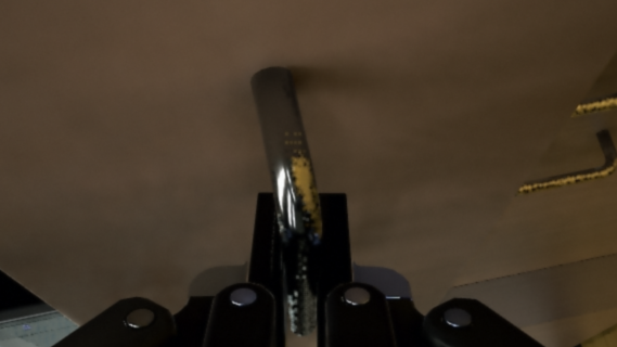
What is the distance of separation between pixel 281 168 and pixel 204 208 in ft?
0.222

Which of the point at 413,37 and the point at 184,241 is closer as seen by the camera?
the point at 413,37

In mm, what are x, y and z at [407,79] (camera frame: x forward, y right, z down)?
(153, 20, -19)

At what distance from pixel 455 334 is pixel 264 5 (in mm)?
65

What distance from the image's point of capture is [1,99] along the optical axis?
0.129 meters

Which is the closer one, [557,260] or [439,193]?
[439,193]

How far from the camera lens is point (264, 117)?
135 mm

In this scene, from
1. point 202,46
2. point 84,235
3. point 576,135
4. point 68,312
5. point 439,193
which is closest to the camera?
point 202,46

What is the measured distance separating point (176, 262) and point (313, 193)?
0.355 feet

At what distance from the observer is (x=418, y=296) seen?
348mm

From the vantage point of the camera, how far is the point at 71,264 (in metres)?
0.210

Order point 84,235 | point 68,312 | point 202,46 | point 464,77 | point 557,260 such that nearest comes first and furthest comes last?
point 202,46 → point 464,77 → point 84,235 → point 68,312 → point 557,260

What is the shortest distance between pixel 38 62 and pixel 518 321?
115.5 centimetres

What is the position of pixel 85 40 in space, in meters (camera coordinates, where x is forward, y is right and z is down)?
(0.119, -0.035, -0.021)

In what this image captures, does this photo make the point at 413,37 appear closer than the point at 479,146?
Yes

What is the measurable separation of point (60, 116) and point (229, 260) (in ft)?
0.359

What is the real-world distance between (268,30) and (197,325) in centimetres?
5.6

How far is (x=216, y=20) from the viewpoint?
0.397ft

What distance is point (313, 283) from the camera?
0.163m

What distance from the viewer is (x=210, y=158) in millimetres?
167

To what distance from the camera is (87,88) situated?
131mm

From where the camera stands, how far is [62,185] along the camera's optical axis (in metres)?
0.164

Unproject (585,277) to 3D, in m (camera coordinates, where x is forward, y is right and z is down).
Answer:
(0.953, 0.354, 0.133)
